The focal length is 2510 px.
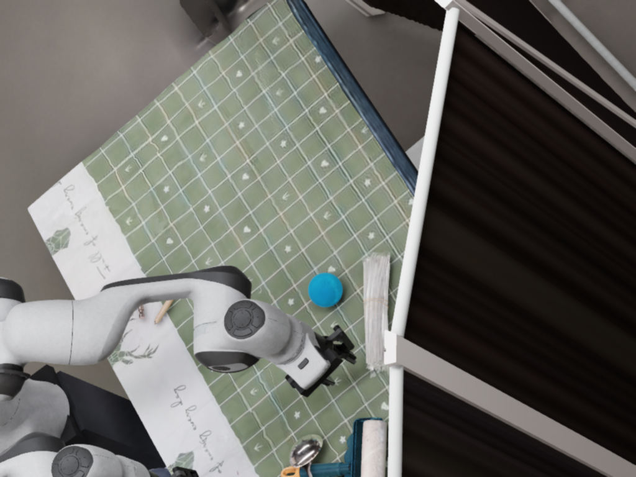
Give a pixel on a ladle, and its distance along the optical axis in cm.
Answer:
(298, 458), 452.7 cm

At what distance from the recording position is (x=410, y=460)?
3247 millimetres

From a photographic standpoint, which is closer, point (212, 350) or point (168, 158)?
point (212, 350)

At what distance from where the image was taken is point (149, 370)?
4.806m

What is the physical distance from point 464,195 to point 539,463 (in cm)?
42.9

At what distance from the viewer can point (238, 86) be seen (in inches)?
192.75

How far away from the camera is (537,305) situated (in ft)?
11.927

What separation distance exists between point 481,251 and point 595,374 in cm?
42.6

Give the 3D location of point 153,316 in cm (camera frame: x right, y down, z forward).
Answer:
(-31.8, 15.0, 484.0)

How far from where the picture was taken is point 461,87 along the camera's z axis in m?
3.422

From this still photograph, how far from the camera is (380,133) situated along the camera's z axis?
4.704m

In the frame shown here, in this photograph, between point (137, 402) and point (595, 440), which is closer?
point (595, 440)

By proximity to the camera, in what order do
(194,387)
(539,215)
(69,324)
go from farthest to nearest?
(194,387)
(69,324)
(539,215)

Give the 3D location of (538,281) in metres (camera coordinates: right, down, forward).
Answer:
(0.320, 0.063, 3.639)

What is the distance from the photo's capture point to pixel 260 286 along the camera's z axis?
186.33 inches

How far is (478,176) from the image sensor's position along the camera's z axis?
11.401 ft

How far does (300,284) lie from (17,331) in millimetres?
672

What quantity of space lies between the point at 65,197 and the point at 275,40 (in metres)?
0.541
